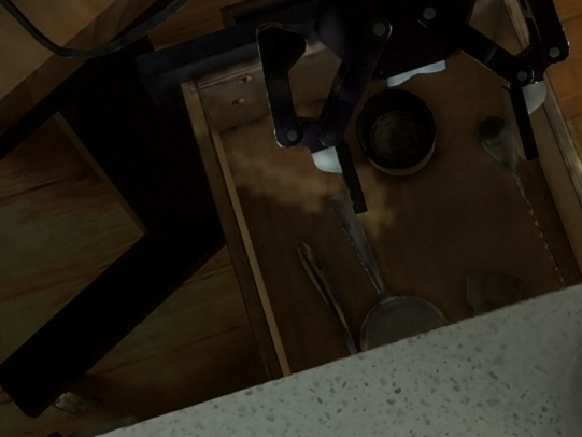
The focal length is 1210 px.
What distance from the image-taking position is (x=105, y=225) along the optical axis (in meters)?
1.648

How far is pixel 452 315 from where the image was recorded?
94.4 centimetres

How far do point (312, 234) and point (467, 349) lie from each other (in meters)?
0.361

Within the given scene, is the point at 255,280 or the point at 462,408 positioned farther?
the point at 255,280

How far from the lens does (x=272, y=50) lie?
1.942 ft

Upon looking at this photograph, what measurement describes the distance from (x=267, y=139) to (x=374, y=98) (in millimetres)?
96

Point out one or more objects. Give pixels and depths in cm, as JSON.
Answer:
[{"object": "bar spoon", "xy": [501, 145], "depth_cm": 97.9}, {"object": "strainer", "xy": [321, 275], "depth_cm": 95.4}, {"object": "black basket", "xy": [401, 101], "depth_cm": 98.9}]

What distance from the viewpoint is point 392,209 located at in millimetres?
976

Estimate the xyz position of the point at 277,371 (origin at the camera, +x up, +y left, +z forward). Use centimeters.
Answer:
(-11.0, 1.0, 86.1)

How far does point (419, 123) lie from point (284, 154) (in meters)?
0.113

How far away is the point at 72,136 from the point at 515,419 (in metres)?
0.634

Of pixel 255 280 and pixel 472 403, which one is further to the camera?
pixel 255 280

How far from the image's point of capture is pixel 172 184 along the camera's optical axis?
1315 millimetres

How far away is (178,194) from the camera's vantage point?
134.6cm

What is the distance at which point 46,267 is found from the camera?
1640 millimetres

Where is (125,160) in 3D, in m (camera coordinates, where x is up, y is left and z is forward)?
(0.055, 0.161, 1.187)

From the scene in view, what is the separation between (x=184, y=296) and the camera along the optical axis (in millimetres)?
1606
